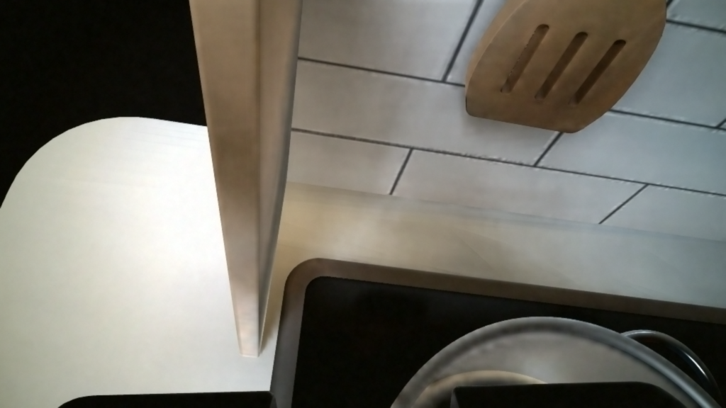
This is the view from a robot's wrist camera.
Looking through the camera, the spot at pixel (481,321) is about 8.4 inches away.
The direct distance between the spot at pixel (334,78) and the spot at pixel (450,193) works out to 3.3 inches.
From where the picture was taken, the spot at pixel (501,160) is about 8.3 inches away.
